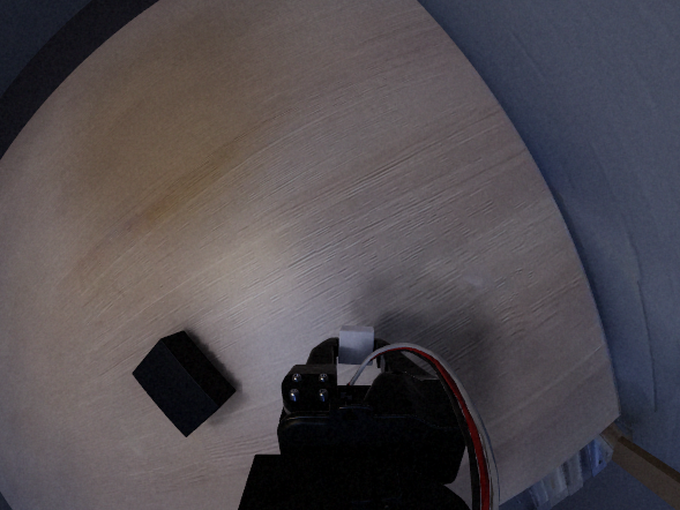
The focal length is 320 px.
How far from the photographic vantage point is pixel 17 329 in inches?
10.63

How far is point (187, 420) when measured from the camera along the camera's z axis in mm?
212

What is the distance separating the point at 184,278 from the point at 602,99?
383 millimetres

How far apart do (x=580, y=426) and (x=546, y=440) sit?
0.04 m

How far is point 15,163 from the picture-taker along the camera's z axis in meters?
0.28

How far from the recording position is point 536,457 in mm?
229

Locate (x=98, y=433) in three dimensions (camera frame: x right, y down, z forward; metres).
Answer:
(-0.281, 0.204, 0.257)

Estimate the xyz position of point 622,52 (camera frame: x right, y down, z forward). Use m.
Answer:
(0.199, -0.146, 0.131)

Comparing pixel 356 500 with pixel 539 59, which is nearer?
pixel 356 500

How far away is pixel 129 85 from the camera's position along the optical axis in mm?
267

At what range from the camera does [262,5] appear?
26.1 centimetres

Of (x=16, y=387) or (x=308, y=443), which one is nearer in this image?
(x=308, y=443)

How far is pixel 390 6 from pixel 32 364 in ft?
1.96

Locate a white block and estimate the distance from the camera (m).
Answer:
(358, 351), 0.174 m

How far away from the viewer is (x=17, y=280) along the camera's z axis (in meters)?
0.27

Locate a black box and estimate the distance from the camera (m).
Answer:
(195, 388), 0.212 m

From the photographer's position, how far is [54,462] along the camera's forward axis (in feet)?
0.86

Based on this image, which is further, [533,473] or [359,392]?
[533,473]
